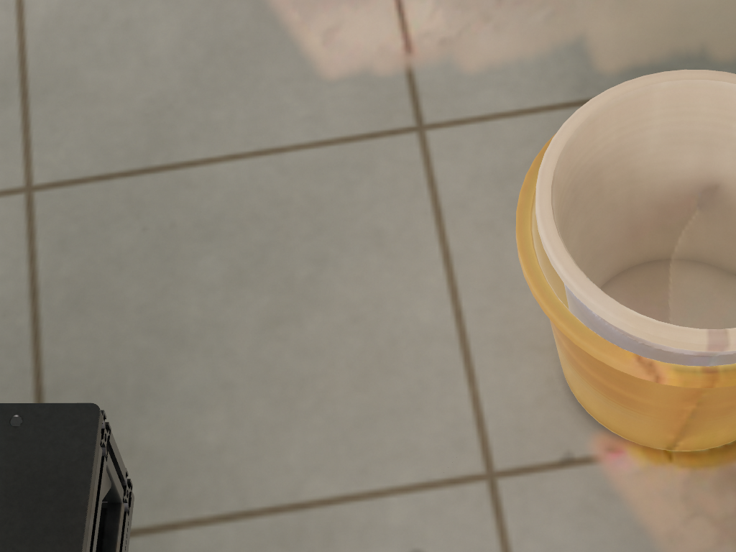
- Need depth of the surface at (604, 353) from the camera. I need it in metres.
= 1.57
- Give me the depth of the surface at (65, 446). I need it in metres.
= 1.31
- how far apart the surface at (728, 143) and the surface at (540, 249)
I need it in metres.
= 0.20
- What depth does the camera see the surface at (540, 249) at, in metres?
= 1.70
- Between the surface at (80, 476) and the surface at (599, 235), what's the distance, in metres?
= 0.67
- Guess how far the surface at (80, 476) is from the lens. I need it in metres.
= 1.29
